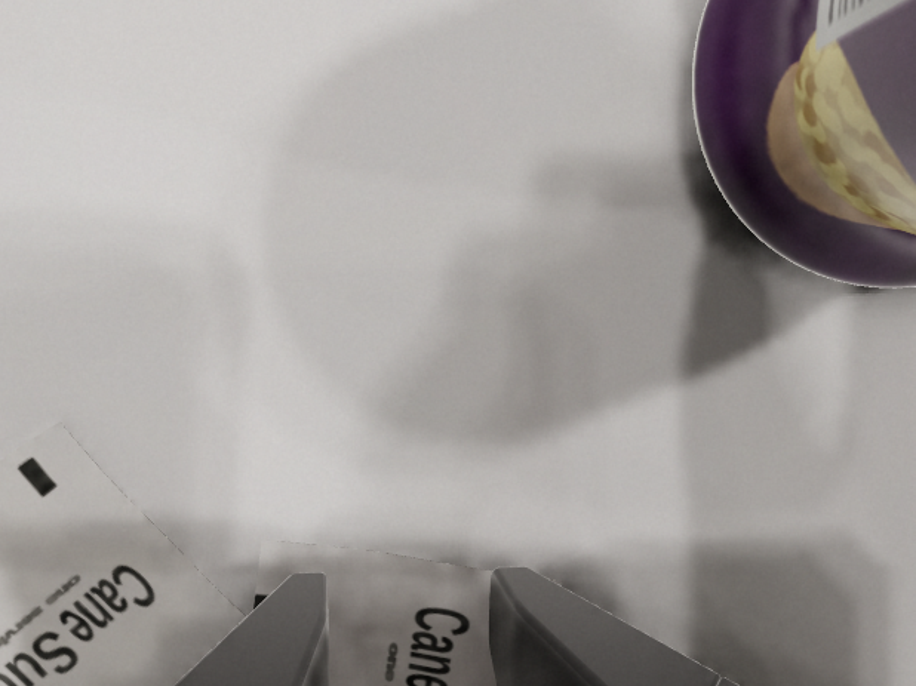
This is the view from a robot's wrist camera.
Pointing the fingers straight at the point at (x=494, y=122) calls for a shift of 0.011 m to the right and 0.055 m up.
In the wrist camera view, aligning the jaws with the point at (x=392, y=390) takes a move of 0.001 m to the left and 0.023 m up.
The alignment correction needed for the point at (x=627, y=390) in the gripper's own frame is 0.028 m to the right and 0.023 m up.
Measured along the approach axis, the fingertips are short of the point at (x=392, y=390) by 0.014 m.
